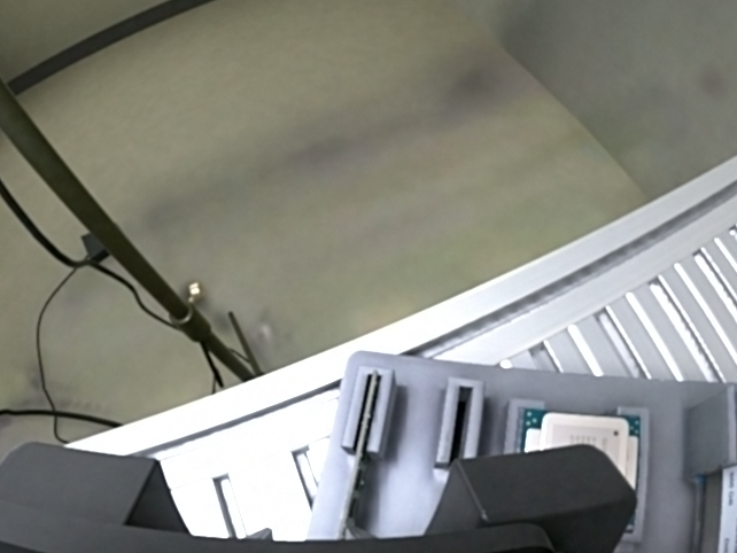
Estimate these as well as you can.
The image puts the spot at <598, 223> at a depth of 111 cm.
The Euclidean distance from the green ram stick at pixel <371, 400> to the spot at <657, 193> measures 122 cm.
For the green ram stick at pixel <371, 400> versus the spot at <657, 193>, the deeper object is the spot at <657, 193>.
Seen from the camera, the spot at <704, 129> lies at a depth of 84 cm.
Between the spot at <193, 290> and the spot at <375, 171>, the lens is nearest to the spot at <193, 290>.
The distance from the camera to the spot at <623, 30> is 93 cm.
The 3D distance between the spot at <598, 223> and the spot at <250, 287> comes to 88 cm.
